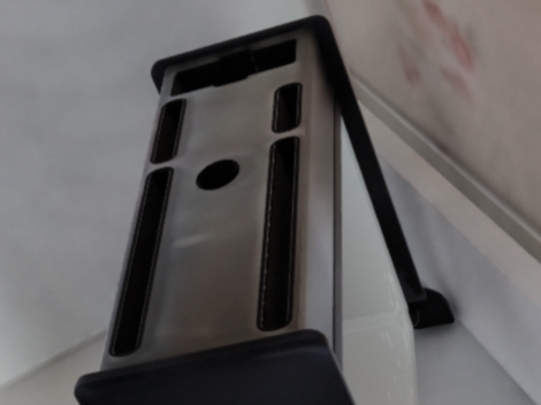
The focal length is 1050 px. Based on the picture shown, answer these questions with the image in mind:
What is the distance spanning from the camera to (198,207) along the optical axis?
15.80 inches

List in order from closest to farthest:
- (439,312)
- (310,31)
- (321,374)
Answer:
(321,374), (310,31), (439,312)

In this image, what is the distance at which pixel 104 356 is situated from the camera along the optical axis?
0.354 metres

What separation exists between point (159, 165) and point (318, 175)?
0.221ft

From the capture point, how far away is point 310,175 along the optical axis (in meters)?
0.400

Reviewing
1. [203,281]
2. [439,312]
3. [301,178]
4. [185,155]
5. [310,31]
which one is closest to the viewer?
[203,281]

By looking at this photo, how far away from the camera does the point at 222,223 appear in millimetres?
388

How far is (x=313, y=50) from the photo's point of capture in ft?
1.540

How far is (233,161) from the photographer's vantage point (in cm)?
41.9

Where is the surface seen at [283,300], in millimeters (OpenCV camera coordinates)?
(5, 35, 373)

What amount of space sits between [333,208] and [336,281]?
0.132ft

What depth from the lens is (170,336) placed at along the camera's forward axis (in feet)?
1.148

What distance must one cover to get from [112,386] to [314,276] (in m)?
0.080

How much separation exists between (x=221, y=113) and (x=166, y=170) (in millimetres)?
38

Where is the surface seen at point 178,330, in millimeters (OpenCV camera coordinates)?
(-31, 43, 351)

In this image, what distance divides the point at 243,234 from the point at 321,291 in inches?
1.37

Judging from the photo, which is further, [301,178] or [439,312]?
[439,312]

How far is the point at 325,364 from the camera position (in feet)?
1.087

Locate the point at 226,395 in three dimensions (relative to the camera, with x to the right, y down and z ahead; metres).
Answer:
(-0.014, 0.063, 0.343)

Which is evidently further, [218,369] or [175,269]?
[175,269]

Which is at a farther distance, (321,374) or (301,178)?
(301,178)

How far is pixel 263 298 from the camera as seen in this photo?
349 millimetres

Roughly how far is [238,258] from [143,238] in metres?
0.051
